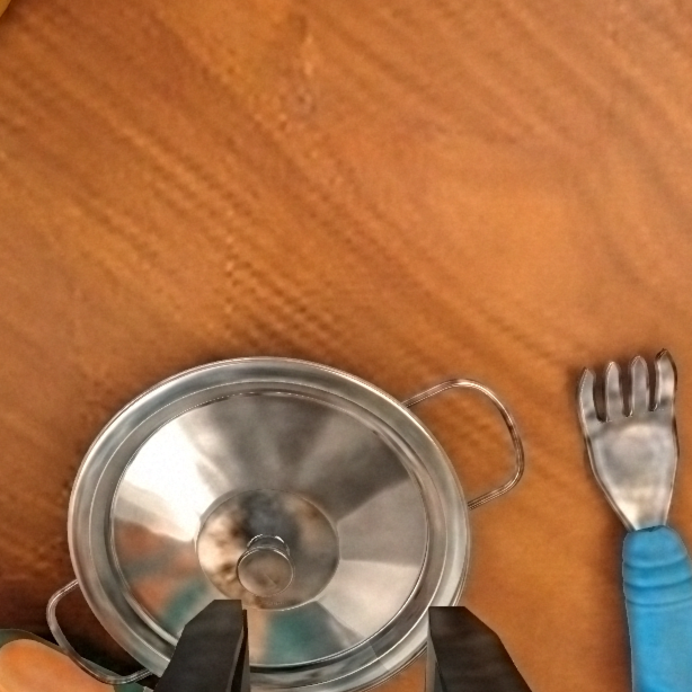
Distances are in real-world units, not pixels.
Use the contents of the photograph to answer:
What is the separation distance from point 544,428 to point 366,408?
66mm

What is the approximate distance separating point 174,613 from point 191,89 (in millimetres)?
134

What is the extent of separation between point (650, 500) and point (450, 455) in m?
0.059

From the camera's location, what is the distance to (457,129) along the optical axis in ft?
0.536

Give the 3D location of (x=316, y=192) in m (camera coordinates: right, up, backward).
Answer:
(-0.008, 0.040, -0.167)

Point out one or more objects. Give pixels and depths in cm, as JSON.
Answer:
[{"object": "silver pan", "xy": [466, 382], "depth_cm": 15.6}, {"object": "fork", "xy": [674, 658], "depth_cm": 19.4}]

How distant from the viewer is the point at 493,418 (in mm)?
188

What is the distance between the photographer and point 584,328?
18.1 cm

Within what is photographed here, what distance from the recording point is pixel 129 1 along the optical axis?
0.152m

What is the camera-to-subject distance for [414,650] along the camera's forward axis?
0.172m

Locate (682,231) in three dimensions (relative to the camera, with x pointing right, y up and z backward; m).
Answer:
(0.088, 0.030, -0.173)

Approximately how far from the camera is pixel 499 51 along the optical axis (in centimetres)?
15.8

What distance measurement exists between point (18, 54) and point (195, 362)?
8.8 cm

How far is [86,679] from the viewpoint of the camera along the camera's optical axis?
18.0cm

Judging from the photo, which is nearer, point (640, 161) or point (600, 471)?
point (640, 161)

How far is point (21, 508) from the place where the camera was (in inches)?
7.54

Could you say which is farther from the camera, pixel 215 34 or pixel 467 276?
pixel 467 276

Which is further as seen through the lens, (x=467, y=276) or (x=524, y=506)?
(x=524, y=506)
